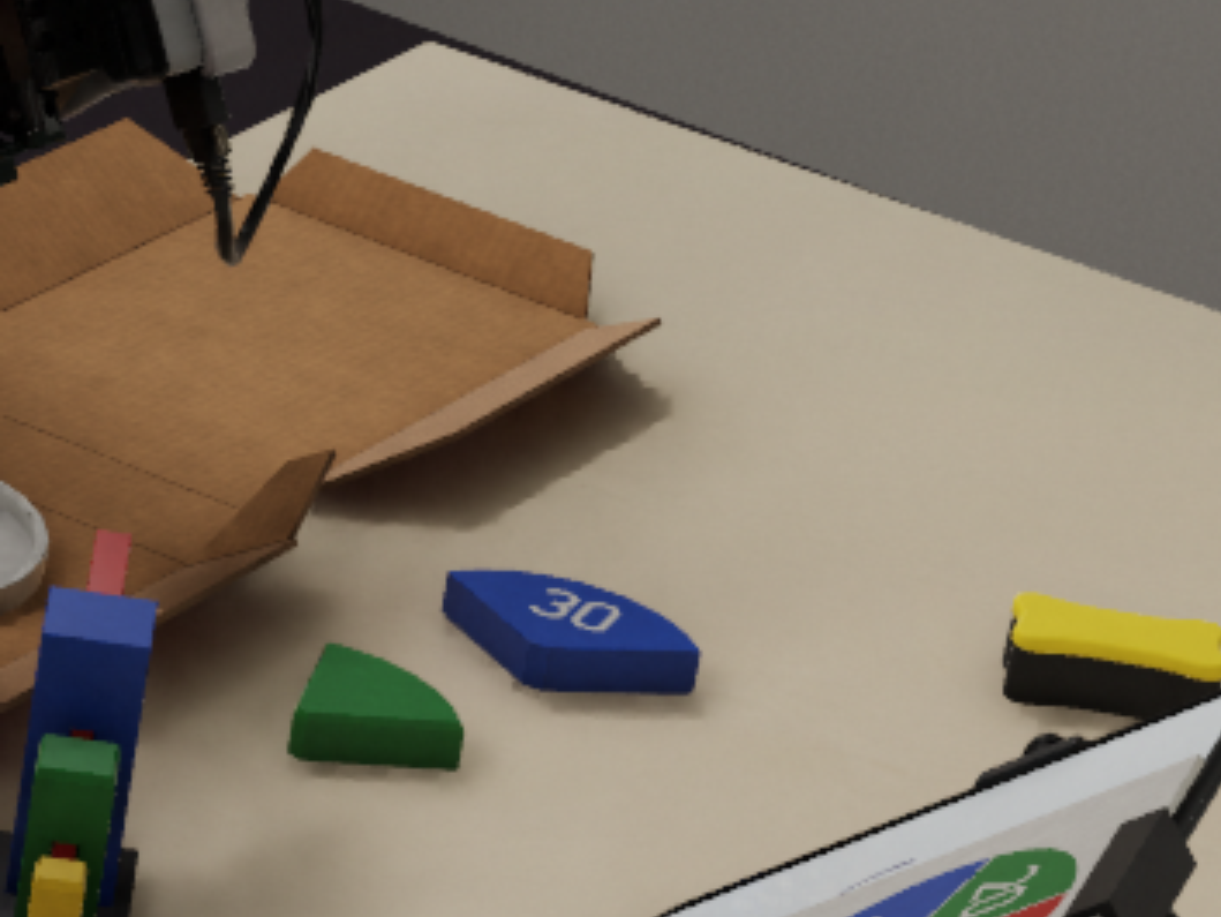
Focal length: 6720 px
### need width of the green slice @ (423, 731)
Use centimeters.
approx. 5cm

### Give me a length estimate for the blue slice @ (534, 641). Use centimeters.
approx. 8cm

### Could you estimate how far the green slice @ (423, 731) is from the camera? Use centimeters.
approx. 200cm

### What depth does the camera see the blue slice @ (534, 641) at? Use centimeters.
approx. 206cm

